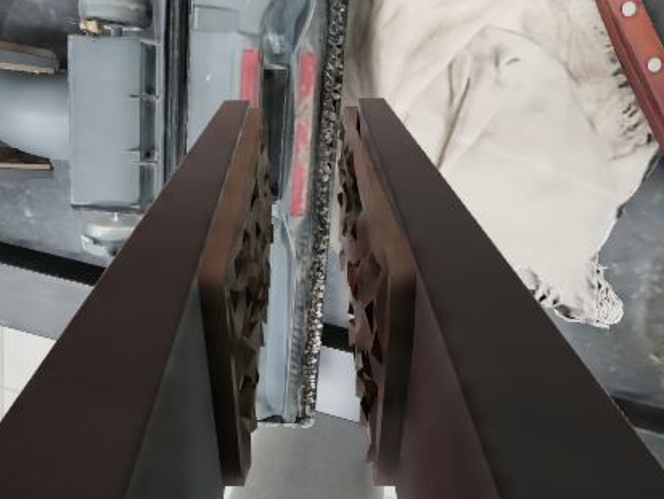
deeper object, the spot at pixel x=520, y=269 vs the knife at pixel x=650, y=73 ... the spot at pixel x=520, y=269
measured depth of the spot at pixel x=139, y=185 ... 8.0 in
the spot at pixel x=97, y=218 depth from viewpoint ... 8.4 in
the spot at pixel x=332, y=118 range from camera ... 7.9 in
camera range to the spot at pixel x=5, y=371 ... 57.0 in
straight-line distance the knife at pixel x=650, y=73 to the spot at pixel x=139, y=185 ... 8.4 in
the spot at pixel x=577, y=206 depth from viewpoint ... 9.1 in
